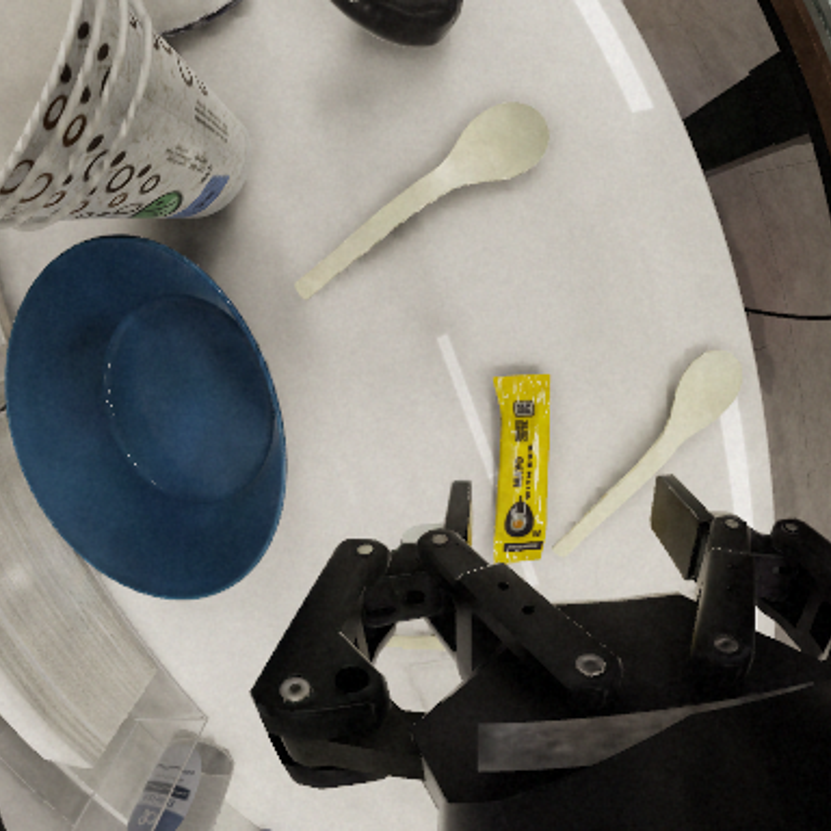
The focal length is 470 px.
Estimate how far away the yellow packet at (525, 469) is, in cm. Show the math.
Actual size ≈ 2.5 cm
Edges: (500, 469), (547, 469)
Apparent size = 547 - 500 = 47 px
Depth = focal length * actual size / apparent size = 470 * 2.5 / 47 = 25.0 cm
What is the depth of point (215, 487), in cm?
24.3
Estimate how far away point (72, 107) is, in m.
0.070
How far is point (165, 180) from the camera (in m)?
0.137
